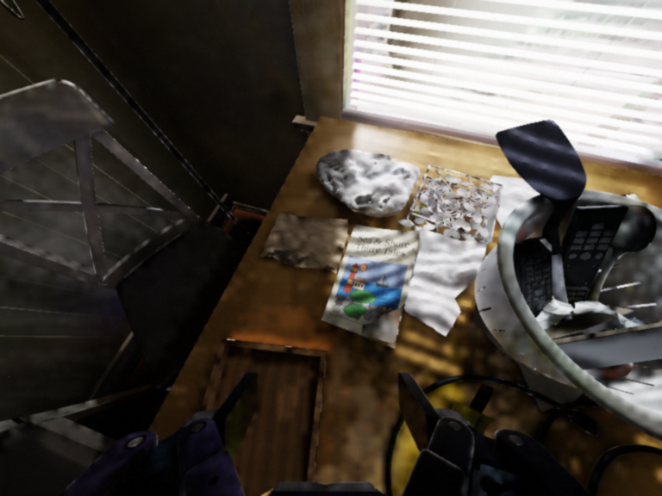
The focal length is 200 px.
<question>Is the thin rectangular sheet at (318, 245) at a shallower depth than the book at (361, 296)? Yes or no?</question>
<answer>no</answer>
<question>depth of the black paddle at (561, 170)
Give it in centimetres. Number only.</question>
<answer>25.3</answer>
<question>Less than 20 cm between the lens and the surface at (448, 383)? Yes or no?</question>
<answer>no</answer>
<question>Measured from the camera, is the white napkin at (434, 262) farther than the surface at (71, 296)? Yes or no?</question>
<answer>no</answer>
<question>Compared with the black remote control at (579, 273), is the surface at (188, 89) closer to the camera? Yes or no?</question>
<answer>no</answer>
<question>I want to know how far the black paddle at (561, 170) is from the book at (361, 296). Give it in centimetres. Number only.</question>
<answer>31.3</answer>
